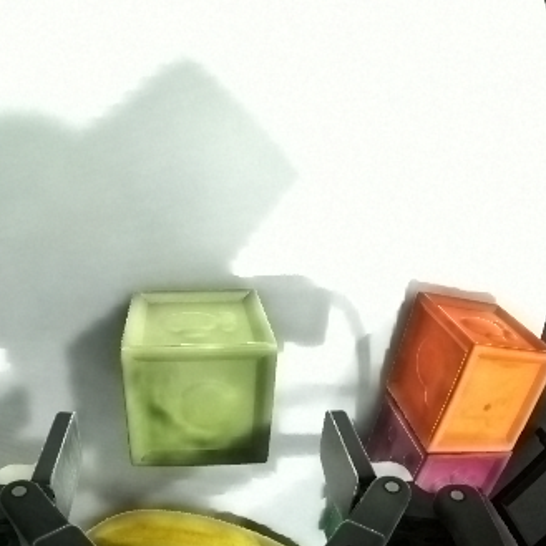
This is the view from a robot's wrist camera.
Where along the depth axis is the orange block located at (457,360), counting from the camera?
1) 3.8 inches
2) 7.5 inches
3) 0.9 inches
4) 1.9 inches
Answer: 2)
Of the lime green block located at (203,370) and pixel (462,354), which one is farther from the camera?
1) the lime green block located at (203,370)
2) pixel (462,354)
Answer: 2)
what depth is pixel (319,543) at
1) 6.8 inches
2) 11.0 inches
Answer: 2)
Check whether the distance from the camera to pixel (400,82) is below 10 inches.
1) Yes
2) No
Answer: 1)
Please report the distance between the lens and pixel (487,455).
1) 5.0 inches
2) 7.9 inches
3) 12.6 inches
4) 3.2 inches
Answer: 2)
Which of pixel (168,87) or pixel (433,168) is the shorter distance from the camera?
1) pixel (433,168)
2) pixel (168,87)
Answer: 2)
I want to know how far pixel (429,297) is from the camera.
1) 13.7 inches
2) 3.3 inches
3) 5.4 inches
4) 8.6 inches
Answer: 4)
